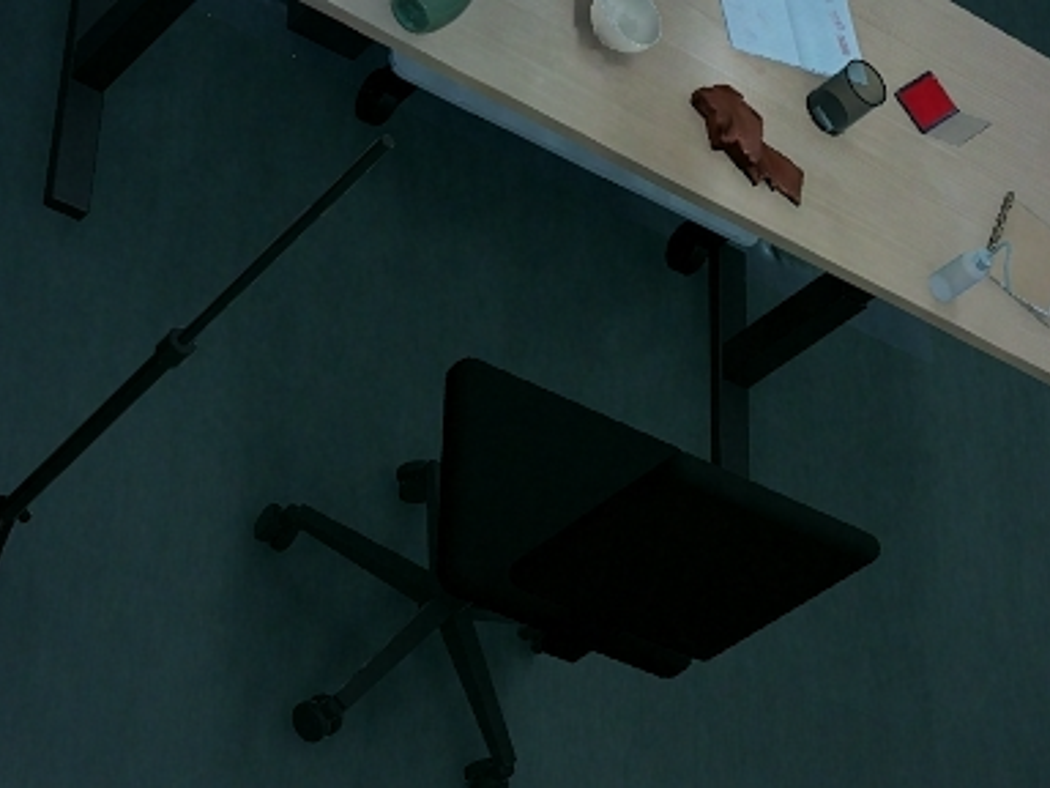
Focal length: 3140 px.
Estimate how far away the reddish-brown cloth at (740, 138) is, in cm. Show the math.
True span: about 24.1 cm
Edge pixels: (697, 89), (798, 204)
Span in pixels = sqrt((798 - 697)^2 + (204 - 89)^2) = 153 px
Distance = focal length * true span / span in pixels = 3140 * 24.1 / 153 = 494.6 cm
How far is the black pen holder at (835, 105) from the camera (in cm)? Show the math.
True span: about 13.2 cm
Edge pixels: (812, 123), (877, 74)
Span in pixels = sqrt((877 - 812)^2 + (123 - 74)^2) = 81 px
Distance = focal length * true span / span in pixels = 3140 * 13.2 / 81 = 511.7 cm
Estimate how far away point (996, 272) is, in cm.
514.2
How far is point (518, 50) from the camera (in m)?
4.643
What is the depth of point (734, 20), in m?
5.008
